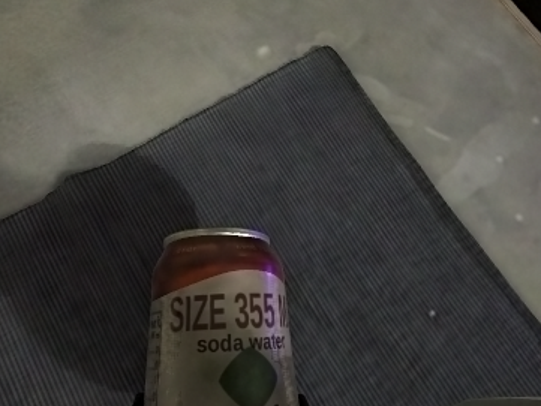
The estimated depth of point (125, 38) from the camera is 22.9 centimetres.
In this image, the depth of point (532, 153) is roughly 29.2 centimetres.
Point (243, 219) appears at a camera distance of 23.1 centimetres.
Point (403, 204) appears at a camera distance of 26.0 centimetres.
As the crow flies, point (159, 149) to point (243, 219) is 7.6 centimetres.
Along the camera's viewing axis, point (159, 149) is 22.3 centimetres out.
The depth of point (132, 289) is 20.7 centimetres.
